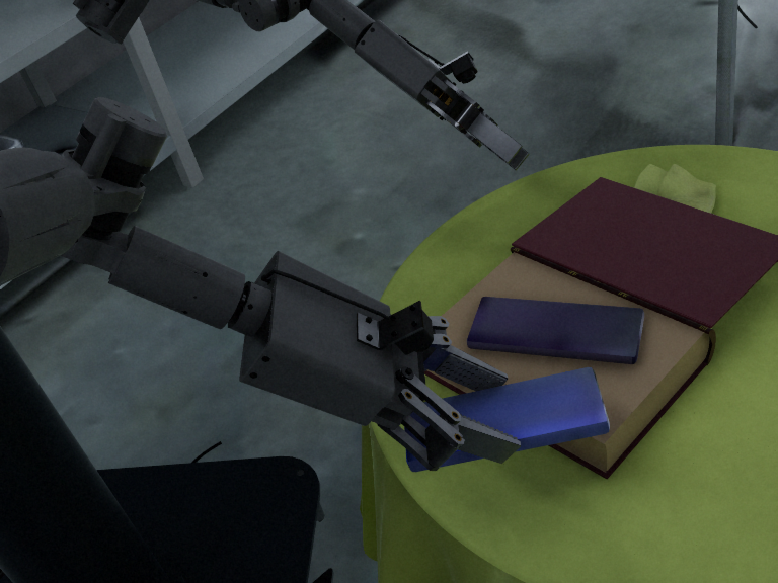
Q: Need the dark purple flat box at 610,329's length. Give it in cm. No need to be exact.
A: 15 cm
Q: What's the camera depth reading for the dark purple flat box at 610,329, in cm? No need to be exact.
A: 78 cm
